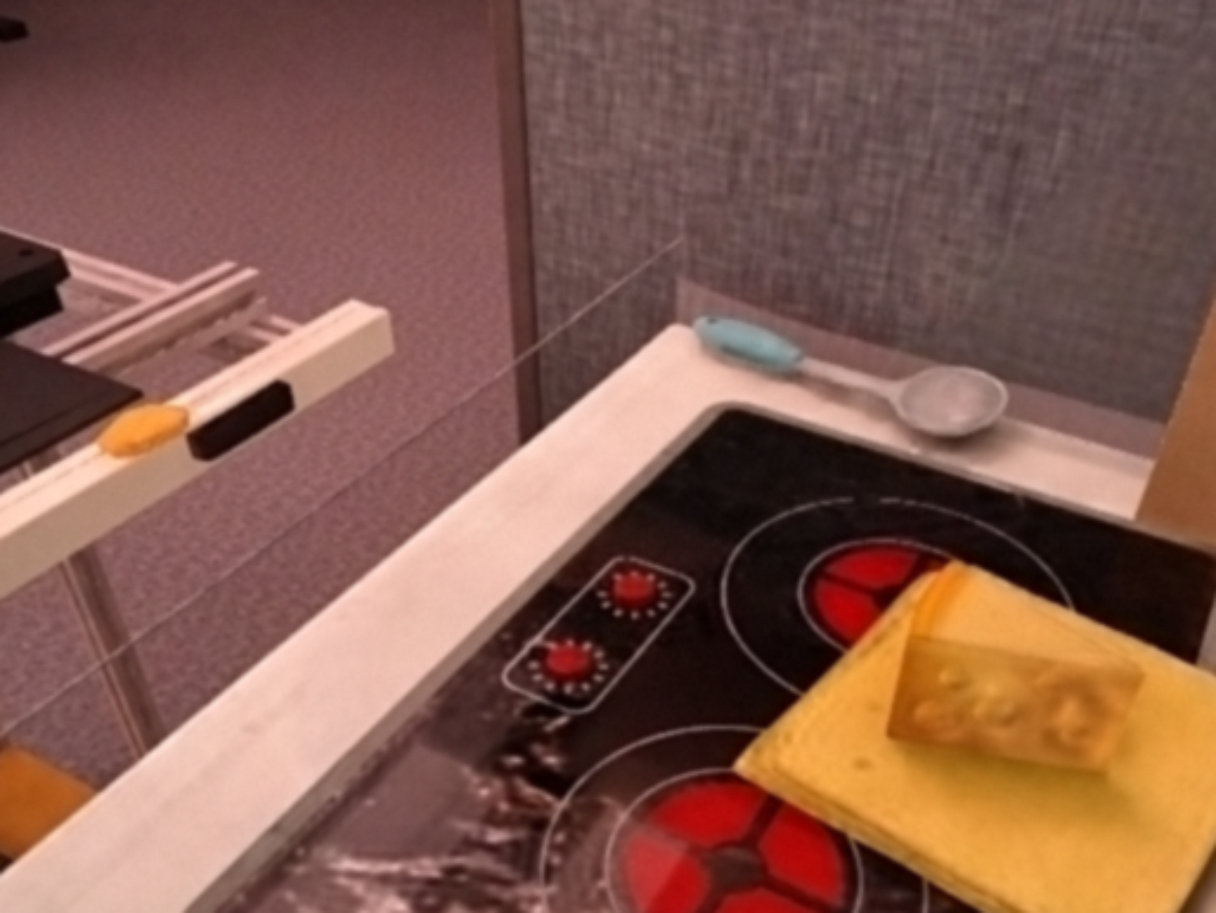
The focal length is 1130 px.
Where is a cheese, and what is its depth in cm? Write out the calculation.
Pixel: (1063, 703)
Edge pixels: (906, 645), (1137, 699)
Size in pixels = √((1137 - 906)² + (699 - 645)²) = 237 px
Real size ≈ 5.6 cm
Depth = focal length · real size / size in pixels = 1130 · 5.6 / 237 = 26.7 cm
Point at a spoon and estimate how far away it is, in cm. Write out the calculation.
Pixel: (980, 396)
Edge pixels: (728, 355), (1002, 411)
Size in pixels = √((1002 - 728)² + (411 - 355)²) = 280 px
Real size ≈ 11.3 cm
Depth = focal length · real size / size in pixels = 1130 · 11.3 / 280 = 45.6 cm
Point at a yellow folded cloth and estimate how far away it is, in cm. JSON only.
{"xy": [1049, 843], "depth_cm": 26.7}
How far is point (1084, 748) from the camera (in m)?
0.28
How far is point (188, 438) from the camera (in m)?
0.40
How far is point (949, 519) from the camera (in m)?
0.38
